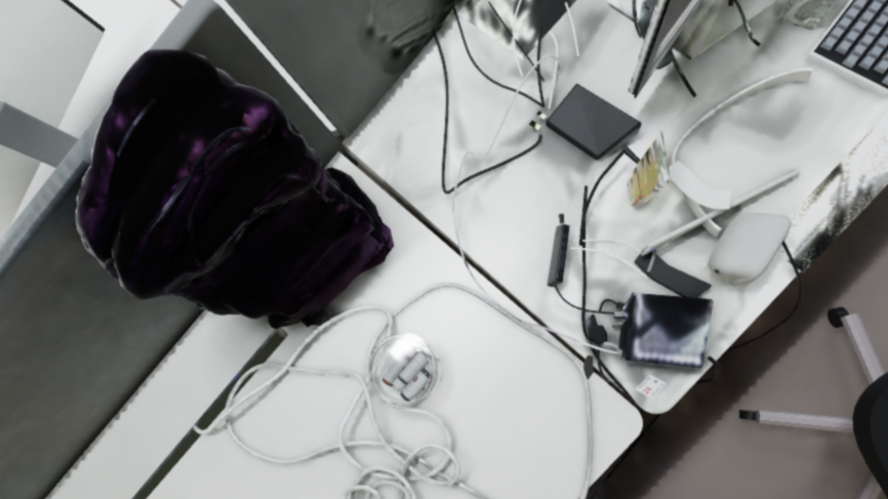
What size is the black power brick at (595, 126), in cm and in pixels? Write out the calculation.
Physical span ≈ 13.1 cm
Opposite edges: (561, 103), (623, 144)
Span in pixels = sqrt((623 - 561)^2 + (144 - 103)^2) = 74 px
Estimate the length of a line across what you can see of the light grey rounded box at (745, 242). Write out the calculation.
Physical span ≈ 8.7 cm
Opposite edges: (725, 230), (772, 259)
Span in pixels = sqrt((772 - 725)^2 + (259 - 230)^2) = 55 px
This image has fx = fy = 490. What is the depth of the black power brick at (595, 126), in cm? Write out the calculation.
Depth = focal length * physical span / span in pixels = 490 * 13.1 / 74 = 86.7 cm
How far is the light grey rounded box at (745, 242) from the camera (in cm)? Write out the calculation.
Depth = focal length * physical span / span in pixels = 490 * 8.7 / 55 = 77.5 cm
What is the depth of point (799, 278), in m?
0.78
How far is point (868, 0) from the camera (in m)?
0.80
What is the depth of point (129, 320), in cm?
88.0
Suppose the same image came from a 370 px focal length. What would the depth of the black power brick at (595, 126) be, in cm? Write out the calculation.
Depth = focal length * physical span / span in pixels = 370 * 13.1 / 74 = 65.5 cm
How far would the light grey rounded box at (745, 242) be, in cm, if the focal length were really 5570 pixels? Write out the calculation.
Depth = focal length * physical span / span in pixels = 5570 * 8.7 / 55 = 881.1 cm
